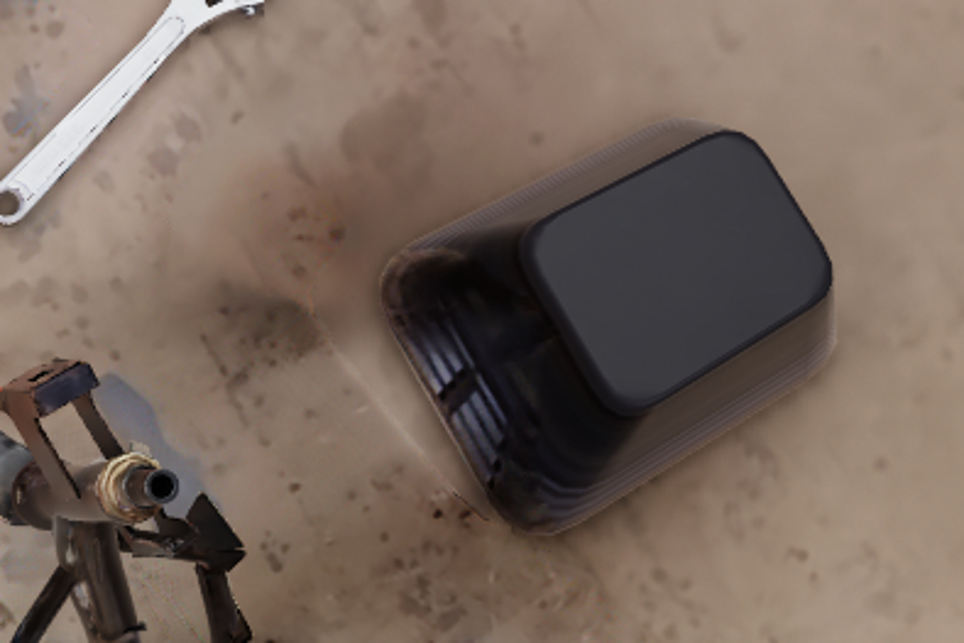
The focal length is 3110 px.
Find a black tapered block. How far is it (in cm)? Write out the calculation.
Pixel: (585, 284)
Endpoints: (437, 415), (800, 207)
Span in the image = sqrt((800 - 437)^2 + (415 - 207)^2) = 418 px
Real span: about 35.9 cm
Depth = focal length * real span / span in the image = 3110 * 35.9 / 418 = 267.1 cm
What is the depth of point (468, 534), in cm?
263.0
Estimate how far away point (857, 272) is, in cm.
269.2
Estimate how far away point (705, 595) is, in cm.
263.0
